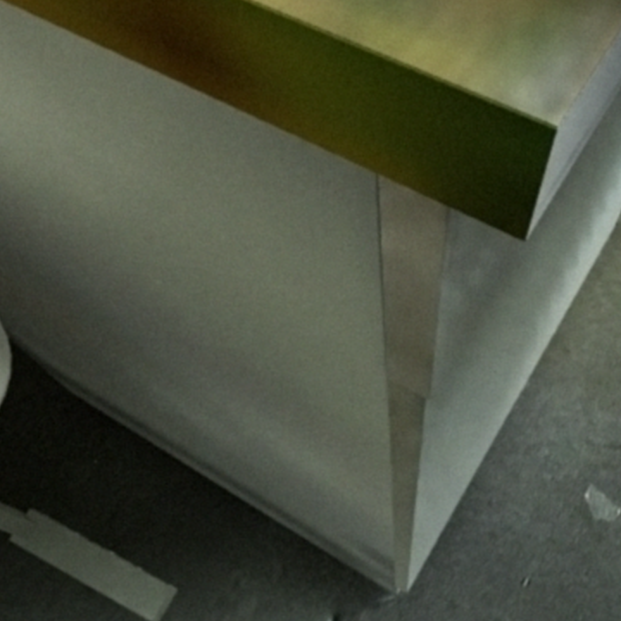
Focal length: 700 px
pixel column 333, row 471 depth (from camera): 17.9 in
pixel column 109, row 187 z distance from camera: 10.4 in
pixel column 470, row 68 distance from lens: 4.1 in
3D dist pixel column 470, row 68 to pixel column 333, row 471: 14.8 in
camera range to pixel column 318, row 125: 5.2 in
